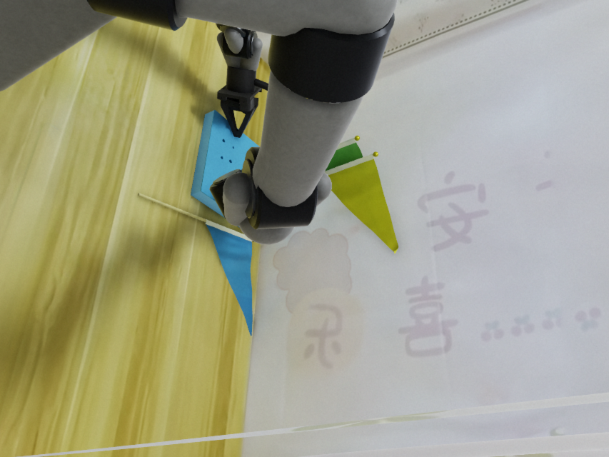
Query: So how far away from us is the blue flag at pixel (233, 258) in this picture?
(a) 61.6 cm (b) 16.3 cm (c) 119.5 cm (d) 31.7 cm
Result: (c)
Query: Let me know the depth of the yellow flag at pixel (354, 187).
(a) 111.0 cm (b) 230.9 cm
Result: (a)
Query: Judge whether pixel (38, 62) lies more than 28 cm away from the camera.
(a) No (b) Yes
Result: (b)
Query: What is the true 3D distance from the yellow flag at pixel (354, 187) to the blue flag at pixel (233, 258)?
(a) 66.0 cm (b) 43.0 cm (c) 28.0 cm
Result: (c)
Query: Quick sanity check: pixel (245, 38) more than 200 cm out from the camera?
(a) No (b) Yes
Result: (a)
